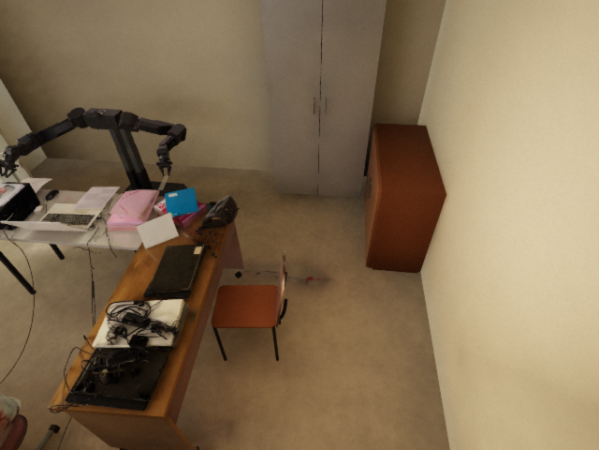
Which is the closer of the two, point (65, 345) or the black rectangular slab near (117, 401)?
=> black rectangular slab near (117, 401)
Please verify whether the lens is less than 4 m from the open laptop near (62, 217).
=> yes
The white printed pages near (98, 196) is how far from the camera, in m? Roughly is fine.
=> 2.6
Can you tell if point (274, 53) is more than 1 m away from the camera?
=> yes
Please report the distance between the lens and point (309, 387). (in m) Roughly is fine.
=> 2.2
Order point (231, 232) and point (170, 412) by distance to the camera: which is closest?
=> point (170, 412)
